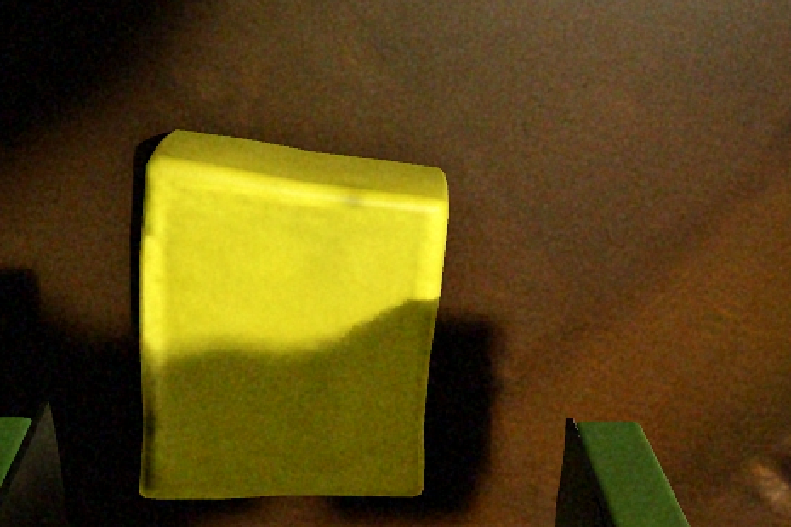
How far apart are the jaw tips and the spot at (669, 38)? around 3.0 inches
